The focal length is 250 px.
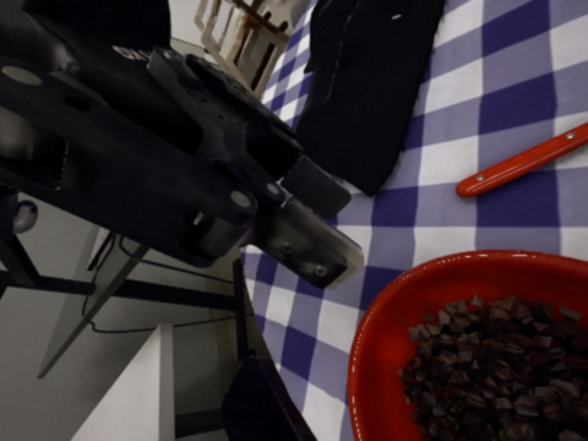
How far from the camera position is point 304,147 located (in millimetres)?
367

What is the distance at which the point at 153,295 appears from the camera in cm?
111.3

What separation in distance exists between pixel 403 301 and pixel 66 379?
135.7cm

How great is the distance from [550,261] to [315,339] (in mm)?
201

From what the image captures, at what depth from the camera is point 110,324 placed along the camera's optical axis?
118.0cm

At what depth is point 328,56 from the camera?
39.7 cm

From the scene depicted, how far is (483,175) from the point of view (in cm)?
19.8

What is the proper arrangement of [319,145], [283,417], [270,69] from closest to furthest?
[319,145]
[283,417]
[270,69]

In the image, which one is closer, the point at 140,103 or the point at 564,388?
the point at 140,103

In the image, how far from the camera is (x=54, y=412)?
85.1cm

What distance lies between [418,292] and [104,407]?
864 millimetres

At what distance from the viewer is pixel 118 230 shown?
0.062m

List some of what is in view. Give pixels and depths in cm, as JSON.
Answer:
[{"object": "red handled spoon", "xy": [478, 180], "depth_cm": 19.9}, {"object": "red bowl", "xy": [380, 328], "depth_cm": 17.8}, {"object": "dark brown chunks", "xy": [494, 371], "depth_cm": 14.9}]

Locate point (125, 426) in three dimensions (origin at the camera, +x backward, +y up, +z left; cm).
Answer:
(-50.4, -43.2, 35.5)

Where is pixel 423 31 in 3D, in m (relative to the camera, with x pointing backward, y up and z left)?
(-0.281, 0.206, -0.138)

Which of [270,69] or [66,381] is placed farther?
[270,69]

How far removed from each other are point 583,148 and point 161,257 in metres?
1.914

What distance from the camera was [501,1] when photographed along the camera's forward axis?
9.62 inches
